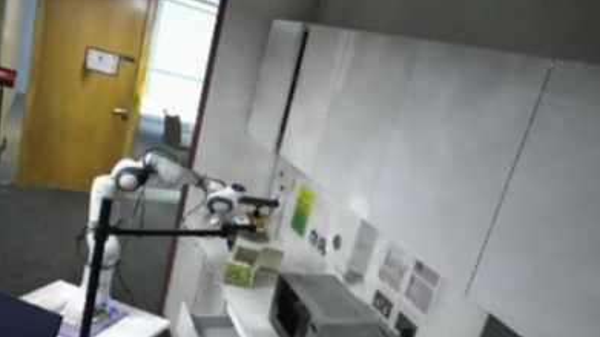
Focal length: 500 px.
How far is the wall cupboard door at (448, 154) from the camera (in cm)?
164.4
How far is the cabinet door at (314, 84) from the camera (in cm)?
252.1
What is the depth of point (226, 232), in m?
1.96
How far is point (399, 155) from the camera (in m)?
1.88
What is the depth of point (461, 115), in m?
1.64
